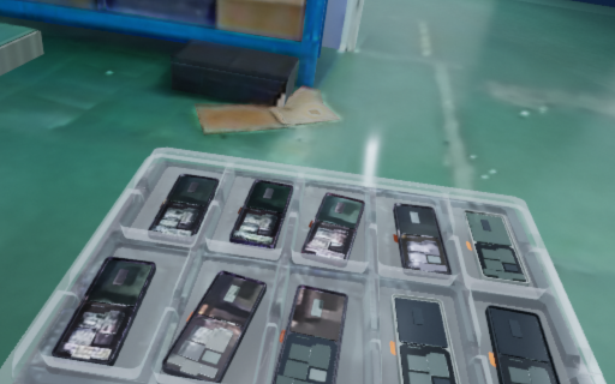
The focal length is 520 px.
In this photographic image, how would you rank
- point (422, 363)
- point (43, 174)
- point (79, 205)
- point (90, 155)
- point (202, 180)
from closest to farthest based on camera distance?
point (422, 363) → point (202, 180) → point (79, 205) → point (43, 174) → point (90, 155)

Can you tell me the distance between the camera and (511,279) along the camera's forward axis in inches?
22.60

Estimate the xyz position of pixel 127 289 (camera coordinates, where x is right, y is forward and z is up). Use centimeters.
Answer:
(-17.3, 49.8, -9.4)

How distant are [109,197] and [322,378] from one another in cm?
140.9

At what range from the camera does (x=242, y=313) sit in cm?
49.0

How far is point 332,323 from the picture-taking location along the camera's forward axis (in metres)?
0.493

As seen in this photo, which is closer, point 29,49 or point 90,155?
point 29,49

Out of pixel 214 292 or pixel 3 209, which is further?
pixel 3 209

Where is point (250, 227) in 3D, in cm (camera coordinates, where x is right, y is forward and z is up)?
(-6.5, 59.8, -4.1)

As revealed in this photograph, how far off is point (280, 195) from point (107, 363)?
301 millimetres

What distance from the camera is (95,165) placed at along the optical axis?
6.012ft

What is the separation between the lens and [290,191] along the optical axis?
0.672m

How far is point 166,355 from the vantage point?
1.441 feet

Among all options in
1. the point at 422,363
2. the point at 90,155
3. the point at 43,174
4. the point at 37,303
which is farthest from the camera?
the point at 90,155

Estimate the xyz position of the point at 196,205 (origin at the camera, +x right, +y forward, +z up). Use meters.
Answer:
(-0.133, 0.623, -0.017)

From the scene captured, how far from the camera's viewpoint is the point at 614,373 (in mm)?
1345

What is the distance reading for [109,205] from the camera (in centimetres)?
164.4

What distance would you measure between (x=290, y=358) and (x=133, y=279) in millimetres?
176

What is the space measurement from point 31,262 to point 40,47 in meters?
1.020

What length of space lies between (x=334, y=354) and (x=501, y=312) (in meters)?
0.185

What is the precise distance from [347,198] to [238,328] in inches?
9.99

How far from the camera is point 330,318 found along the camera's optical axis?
0.498 meters

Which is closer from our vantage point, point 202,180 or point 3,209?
point 202,180
